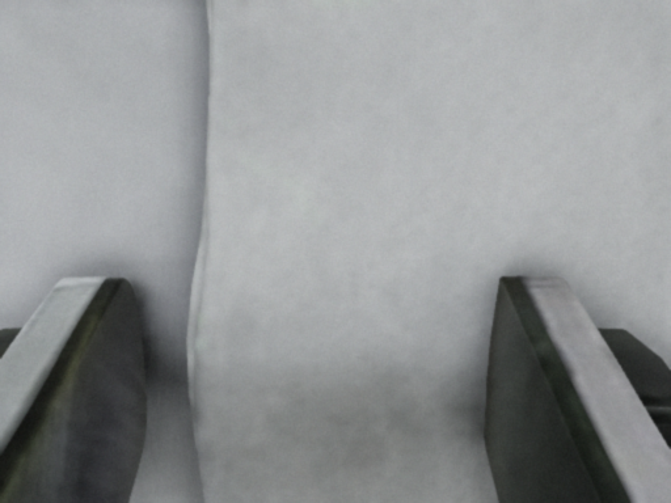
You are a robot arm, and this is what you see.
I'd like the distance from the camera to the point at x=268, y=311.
roughly 6.8 centimetres

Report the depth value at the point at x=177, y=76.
roughly 7.1 centimetres

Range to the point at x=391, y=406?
roughly 7.9 centimetres

